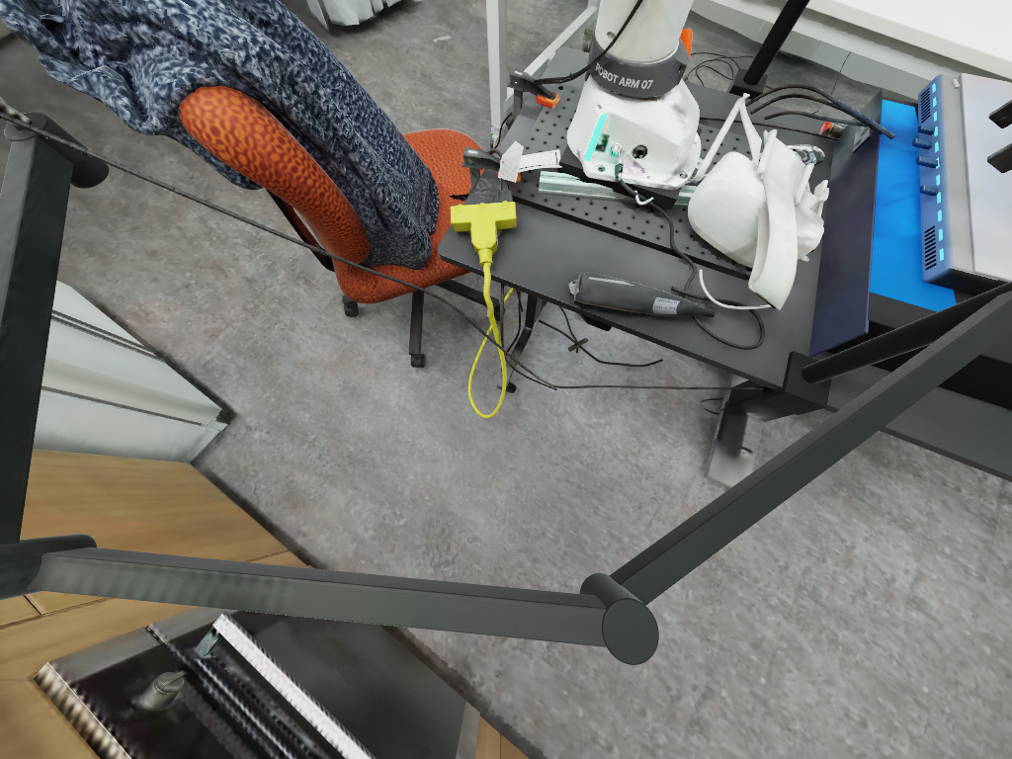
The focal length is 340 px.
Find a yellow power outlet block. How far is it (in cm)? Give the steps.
Location: (478, 222)
Edge pixels: (482, 202), (487, 262)
Span in pixels = √((487 − 482)² + (262 − 202)²) = 60 px
Physical span ≈ 10.3 cm
Depth = focal length × physical span ÷ span in pixels = 340 × 10.3 ÷ 60 = 58.4 cm
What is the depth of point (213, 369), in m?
1.325
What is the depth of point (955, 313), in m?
0.333
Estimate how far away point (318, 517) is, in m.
1.157
